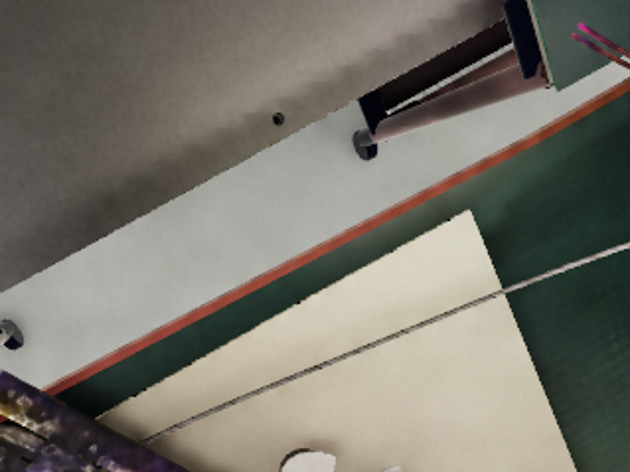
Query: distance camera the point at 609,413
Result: 102 millimeters
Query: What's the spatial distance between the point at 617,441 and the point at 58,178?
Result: 413 millimeters
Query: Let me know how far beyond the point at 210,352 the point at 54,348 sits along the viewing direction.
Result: 704 millimeters
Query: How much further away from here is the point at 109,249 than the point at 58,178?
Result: 390 millimeters
